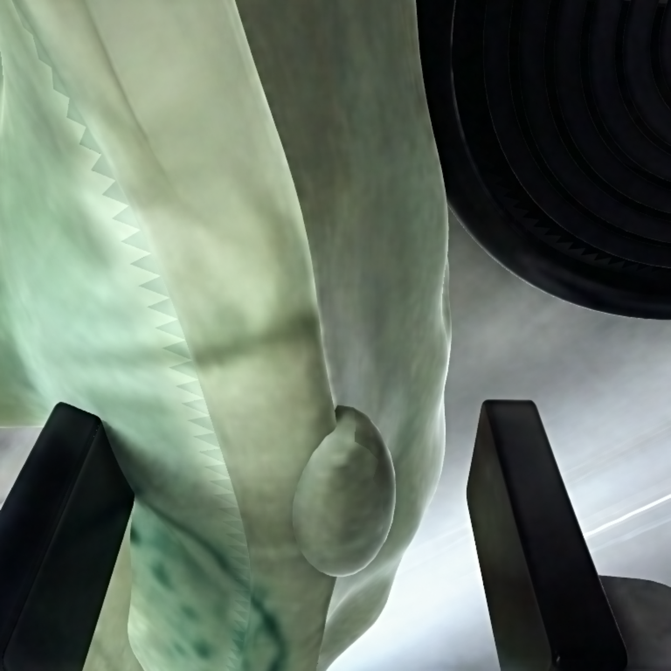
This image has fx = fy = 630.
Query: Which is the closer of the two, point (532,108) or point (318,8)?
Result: point (318,8)
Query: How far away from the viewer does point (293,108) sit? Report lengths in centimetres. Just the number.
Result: 6.2
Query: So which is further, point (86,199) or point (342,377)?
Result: point (342,377)
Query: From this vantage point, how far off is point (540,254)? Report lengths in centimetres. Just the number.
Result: 27.3
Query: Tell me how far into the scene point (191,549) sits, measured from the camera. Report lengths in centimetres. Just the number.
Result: 9.9
